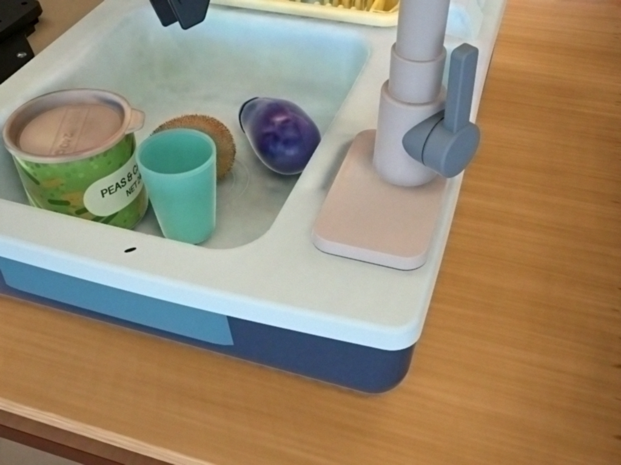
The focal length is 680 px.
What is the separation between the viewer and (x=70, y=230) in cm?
29.6

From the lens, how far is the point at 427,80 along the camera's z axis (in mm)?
274

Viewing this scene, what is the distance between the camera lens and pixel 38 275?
1.102 ft

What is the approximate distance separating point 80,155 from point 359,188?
0.137m

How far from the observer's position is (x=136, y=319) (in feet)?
1.095

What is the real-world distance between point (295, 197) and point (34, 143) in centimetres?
14.2

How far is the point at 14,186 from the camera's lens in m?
0.373

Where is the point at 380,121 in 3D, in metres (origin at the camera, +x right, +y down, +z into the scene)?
(0.030, -0.048, 0.295)

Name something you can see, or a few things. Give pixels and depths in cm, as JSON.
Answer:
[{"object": "teal cup", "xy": [178, 197], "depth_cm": 34.2}, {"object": "purple eggplant", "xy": [276, 137], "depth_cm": 38.9}, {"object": "faucet spout", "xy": [407, 137], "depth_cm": 28.8}]

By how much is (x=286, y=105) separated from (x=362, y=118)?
0.209 feet

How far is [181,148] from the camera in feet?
1.200

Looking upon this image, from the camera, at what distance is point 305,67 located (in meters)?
0.454

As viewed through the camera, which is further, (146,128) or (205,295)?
(146,128)

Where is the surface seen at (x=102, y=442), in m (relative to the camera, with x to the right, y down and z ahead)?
(-0.100, 0.101, 0.326)

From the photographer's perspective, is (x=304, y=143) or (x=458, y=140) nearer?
(x=458, y=140)

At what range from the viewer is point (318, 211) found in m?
0.304

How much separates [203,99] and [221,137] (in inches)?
4.17
